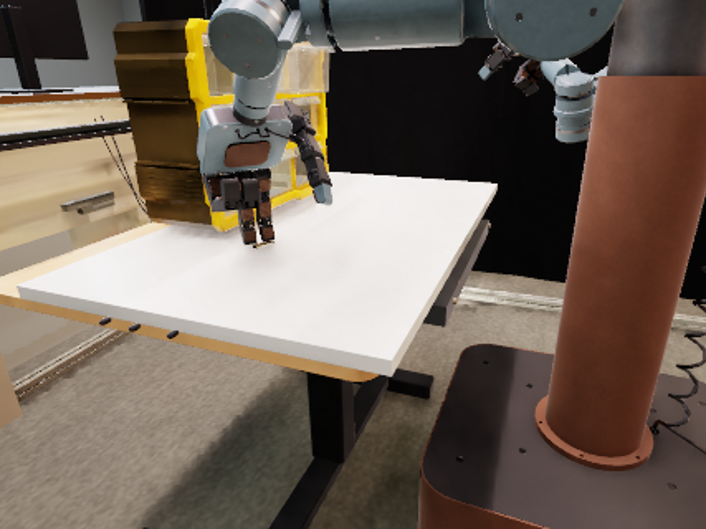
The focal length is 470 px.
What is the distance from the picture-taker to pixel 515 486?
2.314 ft

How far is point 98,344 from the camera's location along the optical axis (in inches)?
62.82

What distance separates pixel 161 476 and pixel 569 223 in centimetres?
171.0

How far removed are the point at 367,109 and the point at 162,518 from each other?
1634 mm

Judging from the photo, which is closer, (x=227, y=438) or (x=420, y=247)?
(x=420, y=247)

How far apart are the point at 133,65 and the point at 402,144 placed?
1.443 m

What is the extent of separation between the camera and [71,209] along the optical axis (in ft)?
5.914

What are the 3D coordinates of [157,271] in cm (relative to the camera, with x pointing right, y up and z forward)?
(-26.1, -1.0, 65.3)

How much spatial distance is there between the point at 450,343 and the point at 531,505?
0.950m

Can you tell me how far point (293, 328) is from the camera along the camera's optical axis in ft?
1.641

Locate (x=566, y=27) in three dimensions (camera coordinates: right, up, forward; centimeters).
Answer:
(12.4, 13.7, 26.7)

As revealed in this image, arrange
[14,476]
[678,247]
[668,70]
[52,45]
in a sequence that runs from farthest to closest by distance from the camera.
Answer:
[52,45], [14,476], [678,247], [668,70]

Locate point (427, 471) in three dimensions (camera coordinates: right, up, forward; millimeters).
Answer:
(118, -327, 740)

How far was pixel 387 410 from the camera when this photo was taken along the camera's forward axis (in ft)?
4.274

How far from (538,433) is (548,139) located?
1387 mm

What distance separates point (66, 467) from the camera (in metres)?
1.162

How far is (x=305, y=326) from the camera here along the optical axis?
1.649 ft

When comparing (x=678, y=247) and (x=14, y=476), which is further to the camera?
(x=14, y=476)

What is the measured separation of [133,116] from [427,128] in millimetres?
1447

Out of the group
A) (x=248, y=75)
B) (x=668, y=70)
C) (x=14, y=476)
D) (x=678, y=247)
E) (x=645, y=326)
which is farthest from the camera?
(x=14, y=476)

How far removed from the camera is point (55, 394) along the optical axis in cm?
142.8

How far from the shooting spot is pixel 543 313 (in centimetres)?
179.7

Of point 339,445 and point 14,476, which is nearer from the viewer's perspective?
point 339,445
